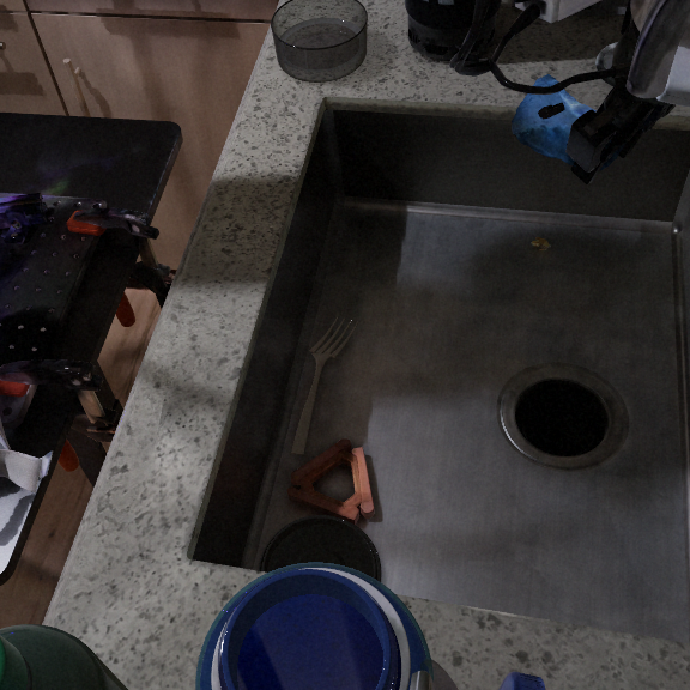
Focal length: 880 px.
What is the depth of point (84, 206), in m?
1.021
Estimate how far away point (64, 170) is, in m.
1.079
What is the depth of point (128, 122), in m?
1.120
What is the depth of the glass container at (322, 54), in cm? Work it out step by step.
Physical size ≈ 9.7 cm
Edges: (274, 41), (366, 41)
Size in the image = 366 - 274 = 92 px
Depth = focal length * physical size / size in the image = 880 * 9.7 / 92 = 92.8 cm
